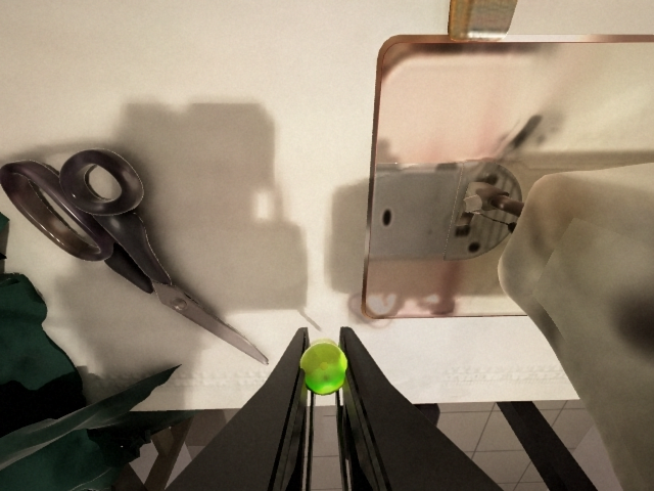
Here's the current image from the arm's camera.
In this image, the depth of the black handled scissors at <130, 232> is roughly 16.8 centimeters.
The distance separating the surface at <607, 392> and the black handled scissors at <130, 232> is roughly 22.4 centimeters.
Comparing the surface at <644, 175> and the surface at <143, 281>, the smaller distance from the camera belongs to the surface at <644, 175>.
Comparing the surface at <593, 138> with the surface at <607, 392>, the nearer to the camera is the surface at <607, 392>.
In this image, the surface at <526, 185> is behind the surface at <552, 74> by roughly 2.7 centimeters.
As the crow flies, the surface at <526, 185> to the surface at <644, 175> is 10.1 centimeters.
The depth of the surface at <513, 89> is 15.0 centimeters.
